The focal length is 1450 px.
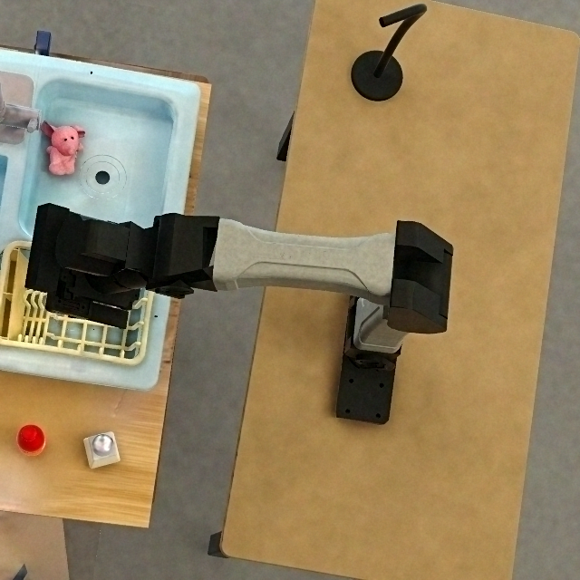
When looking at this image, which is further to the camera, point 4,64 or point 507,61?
point 507,61

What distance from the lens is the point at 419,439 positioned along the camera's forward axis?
1.89 m

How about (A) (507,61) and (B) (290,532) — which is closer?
(B) (290,532)

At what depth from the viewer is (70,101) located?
72.80 inches

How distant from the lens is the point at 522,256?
1.96 metres

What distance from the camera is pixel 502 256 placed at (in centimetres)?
195.6

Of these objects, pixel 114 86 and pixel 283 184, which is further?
pixel 283 184

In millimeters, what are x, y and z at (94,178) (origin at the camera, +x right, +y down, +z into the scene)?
(-248, -142, 1839)

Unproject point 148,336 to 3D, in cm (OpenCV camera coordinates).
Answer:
(-17.2, 5.7, 175.0)

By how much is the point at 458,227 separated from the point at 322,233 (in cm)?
18.7

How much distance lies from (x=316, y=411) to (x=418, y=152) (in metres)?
0.38

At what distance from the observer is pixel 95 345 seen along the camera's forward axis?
5.856 ft

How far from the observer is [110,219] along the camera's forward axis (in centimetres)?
182.8

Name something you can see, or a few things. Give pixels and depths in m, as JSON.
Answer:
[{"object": "pink stuffed toy", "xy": [62, 140], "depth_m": 1.811}, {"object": "yellow dish rack", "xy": [8, 306], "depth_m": 1.766}, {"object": "white shaker", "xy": [99, 445], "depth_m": 1.726}, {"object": "blue clamp", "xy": [41, 43], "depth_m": 1.844}]

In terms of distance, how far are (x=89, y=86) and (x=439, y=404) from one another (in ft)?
2.00

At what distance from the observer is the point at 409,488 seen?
1.87 metres

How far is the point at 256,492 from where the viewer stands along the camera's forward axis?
1.84 metres

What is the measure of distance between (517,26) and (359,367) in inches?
21.51
